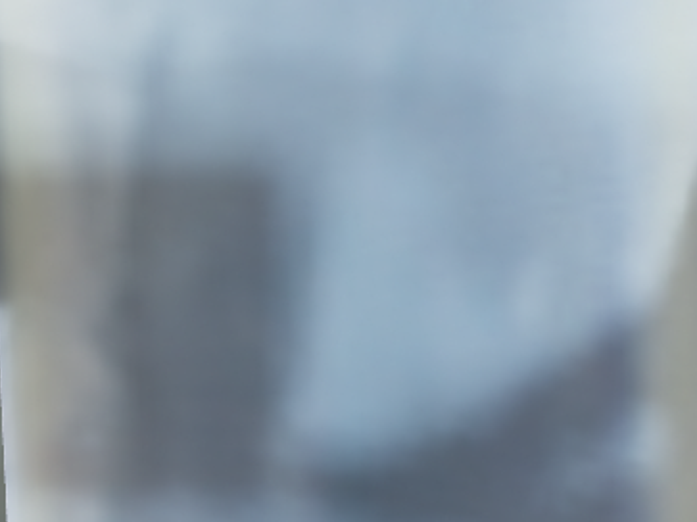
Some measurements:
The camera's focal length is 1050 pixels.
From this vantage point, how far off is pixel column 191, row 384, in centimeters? 8.4 centimeters
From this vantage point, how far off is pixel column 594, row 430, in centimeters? 8.4 centimeters
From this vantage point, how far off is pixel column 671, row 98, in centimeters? 8.2 centimeters
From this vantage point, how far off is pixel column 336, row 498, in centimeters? 8.5 centimeters
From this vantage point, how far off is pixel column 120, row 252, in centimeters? 8.3 centimeters
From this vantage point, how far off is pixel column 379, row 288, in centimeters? 8.3 centimeters
